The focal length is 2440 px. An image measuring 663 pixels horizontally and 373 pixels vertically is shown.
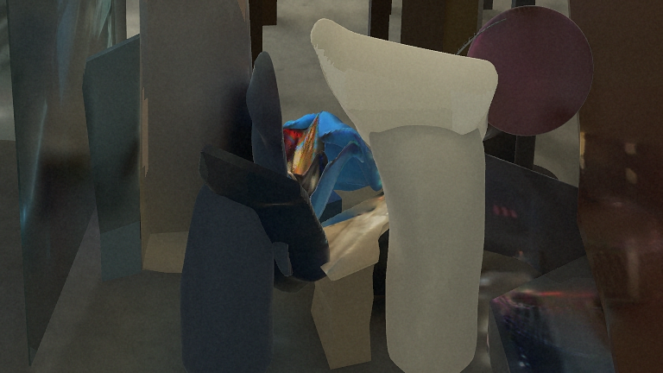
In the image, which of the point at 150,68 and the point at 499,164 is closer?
the point at 150,68

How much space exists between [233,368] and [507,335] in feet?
1.678

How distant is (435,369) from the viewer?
4.561 metres

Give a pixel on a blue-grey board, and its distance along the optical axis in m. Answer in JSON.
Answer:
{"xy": [117, 142], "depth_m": 4.643}

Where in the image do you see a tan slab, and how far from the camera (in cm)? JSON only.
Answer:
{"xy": [351, 296], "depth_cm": 454.2}

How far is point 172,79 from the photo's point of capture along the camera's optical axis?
4.472m

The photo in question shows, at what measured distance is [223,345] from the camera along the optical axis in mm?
4504

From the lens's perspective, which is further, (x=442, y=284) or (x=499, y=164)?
(x=499, y=164)

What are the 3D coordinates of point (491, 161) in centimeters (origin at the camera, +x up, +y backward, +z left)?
(5.1, -504.3, -33.1)

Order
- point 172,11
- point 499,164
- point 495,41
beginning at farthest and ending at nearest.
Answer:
point 499,164 > point 495,41 > point 172,11

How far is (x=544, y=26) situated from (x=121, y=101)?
826 mm

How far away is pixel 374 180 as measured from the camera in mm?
4734

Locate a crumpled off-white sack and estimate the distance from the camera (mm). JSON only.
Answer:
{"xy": [448, 111], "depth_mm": 4480}

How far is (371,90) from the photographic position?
446.8 centimetres

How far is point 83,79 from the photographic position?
452.5 cm

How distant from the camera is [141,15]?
14.596 feet

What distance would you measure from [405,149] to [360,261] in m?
0.223

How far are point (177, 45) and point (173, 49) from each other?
12 mm

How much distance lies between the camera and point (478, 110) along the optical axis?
448.6cm

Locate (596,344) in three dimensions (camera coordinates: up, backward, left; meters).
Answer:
(-0.291, -4.521, -0.490)
